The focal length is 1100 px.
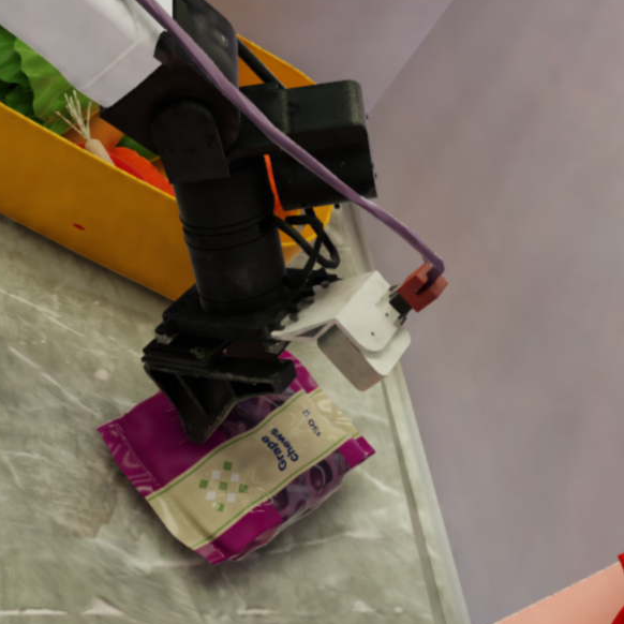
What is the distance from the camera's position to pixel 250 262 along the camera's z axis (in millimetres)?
648

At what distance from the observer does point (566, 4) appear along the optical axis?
884 mm

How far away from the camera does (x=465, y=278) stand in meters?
0.940

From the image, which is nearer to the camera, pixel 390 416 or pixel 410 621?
pixel 410 621

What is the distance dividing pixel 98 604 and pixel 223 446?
0.131 m

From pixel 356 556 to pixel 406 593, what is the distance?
47mm

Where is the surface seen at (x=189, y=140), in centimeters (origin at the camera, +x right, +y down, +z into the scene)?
(-6.4, -8.9, 57.2)

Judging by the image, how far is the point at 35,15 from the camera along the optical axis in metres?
0.518

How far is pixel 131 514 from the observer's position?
2.463 ft

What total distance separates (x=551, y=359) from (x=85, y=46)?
44.6 centimetres

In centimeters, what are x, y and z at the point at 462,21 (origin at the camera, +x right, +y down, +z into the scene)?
(13.9, -26.7, 101.2)

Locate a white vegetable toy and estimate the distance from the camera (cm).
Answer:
(101, 151), 81.5 cm

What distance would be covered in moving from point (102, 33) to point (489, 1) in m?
0.542

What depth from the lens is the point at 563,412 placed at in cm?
80.6

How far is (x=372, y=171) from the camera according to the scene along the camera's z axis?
0.617 m

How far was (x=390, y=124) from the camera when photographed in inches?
43.11

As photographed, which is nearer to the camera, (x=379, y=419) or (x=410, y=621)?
(x=410, y=621)

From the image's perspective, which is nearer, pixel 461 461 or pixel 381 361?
pixel 381 361
